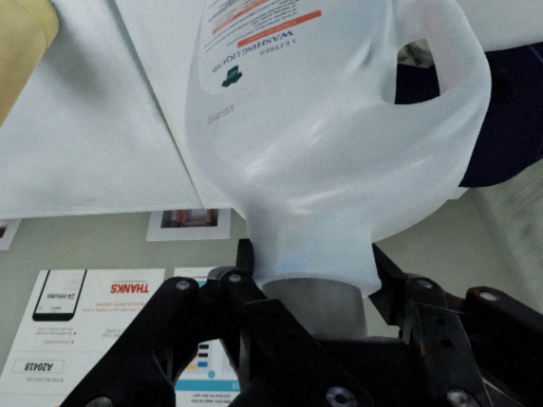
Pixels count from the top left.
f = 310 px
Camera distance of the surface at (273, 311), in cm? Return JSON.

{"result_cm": 9.1}

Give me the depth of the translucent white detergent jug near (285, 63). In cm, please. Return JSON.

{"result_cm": 15.7}

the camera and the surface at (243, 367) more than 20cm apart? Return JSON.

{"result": false}

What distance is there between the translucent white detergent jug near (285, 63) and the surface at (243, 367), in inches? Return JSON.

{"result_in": 5.4}

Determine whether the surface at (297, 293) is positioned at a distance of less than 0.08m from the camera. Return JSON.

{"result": false}

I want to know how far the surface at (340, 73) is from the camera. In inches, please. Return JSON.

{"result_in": 5.7}

